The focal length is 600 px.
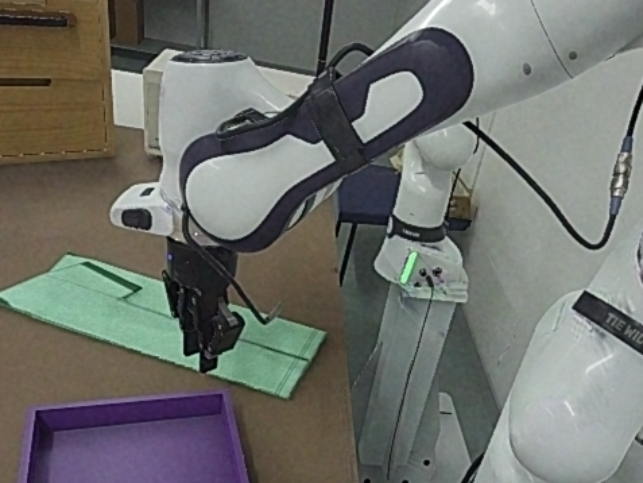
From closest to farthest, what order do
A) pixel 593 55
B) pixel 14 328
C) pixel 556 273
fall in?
pixel 593 55
pixel 14 328
pixel 556 273

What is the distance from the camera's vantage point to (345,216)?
2.308 metres

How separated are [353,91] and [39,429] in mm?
525

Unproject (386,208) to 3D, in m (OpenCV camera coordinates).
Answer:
(0.270, -0.120, 2.382)

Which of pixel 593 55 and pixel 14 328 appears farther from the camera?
pixel 14 328

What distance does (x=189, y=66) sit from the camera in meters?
0.562

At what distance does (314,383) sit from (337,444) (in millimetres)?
115

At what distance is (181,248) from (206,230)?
14.6 centimetres

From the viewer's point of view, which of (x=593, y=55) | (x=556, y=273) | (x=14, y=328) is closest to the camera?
(x=593, y=55)

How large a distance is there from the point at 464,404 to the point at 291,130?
169.6 cm

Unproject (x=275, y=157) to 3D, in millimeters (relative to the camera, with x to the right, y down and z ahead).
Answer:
(-30, -60, 470)

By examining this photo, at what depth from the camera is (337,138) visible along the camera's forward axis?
1.475ft

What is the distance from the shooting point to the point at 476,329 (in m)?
2.176

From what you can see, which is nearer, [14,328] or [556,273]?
[14,328]

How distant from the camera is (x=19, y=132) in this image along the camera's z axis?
1292 mm

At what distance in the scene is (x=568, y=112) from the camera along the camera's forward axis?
1.685 metres

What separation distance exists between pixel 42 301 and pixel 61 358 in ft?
0.377

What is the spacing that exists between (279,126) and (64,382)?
19.65 inches

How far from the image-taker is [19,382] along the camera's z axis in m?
0.771

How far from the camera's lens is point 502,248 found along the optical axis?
203.7 cm

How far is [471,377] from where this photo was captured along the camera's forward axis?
82.12 inches

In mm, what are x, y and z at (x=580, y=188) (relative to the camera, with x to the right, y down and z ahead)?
(688, -138, 1543)
